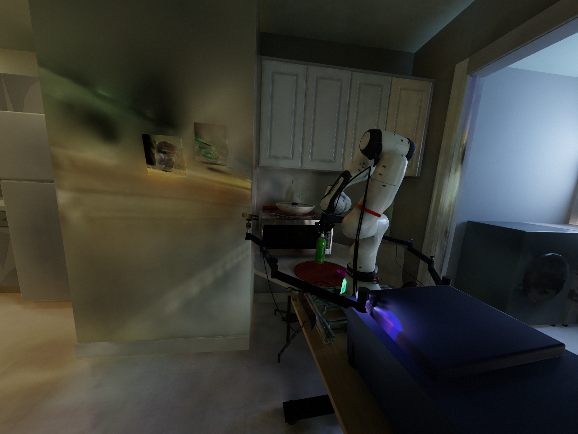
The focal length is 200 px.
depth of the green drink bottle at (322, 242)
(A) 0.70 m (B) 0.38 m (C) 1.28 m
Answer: (C)
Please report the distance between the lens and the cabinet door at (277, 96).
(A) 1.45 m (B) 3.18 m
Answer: (A)
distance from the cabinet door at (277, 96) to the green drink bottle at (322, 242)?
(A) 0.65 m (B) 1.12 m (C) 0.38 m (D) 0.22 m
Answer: (B)
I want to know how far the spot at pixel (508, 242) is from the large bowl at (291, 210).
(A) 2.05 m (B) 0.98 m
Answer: (A)
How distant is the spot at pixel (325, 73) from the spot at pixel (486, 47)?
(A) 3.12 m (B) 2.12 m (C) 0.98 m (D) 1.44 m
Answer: (C)
